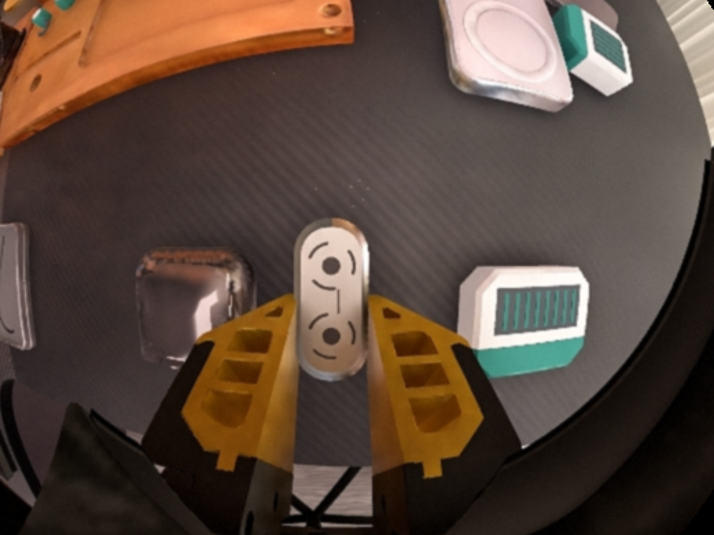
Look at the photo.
Prompt: Can you tell if the white magnetic power bank at pixel (504, 10) is more than 27 cm away from the camera?
[1] No
[2] Yes
Response: [1]

Prompt: Please tell me the depth of the white teal block at pixel (541, 320) as seen from the camera.
[1] 20 cm
[2] 11 cm
Response: [2]

Prompt: Need depth of the spot at pixel (286, 0) from the camera.
[1] 11 cm
[2] 5 cm
Response: [1]

